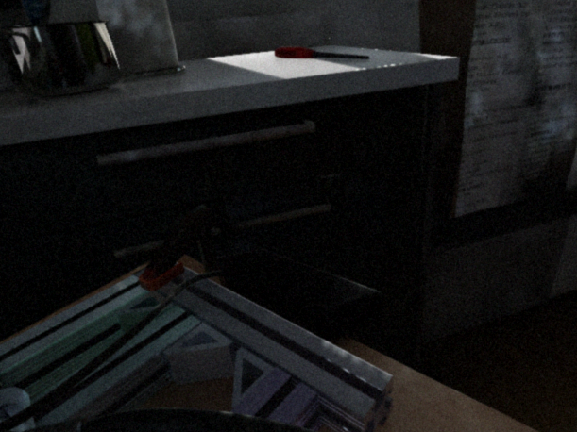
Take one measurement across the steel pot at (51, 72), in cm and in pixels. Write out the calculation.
Physical size: about 10.4 cm
Edge pixels: (33, 96), (34, 24)
Apparent size = sqrt((34 - 33)^2 + (96 - 24)^2) = 72 px
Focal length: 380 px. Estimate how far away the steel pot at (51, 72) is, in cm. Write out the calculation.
Depth = focal length * physical size / apparent size = 380 * 10.4 / 72 = 54.9 cm
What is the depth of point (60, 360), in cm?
31.9
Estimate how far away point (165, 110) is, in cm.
55.3
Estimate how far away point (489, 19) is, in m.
0.80
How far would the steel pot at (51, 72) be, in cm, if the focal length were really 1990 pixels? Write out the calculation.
Depth = focal length * physical size / apparent size = 1990 * 10.4 / 72 = 287.4 cm
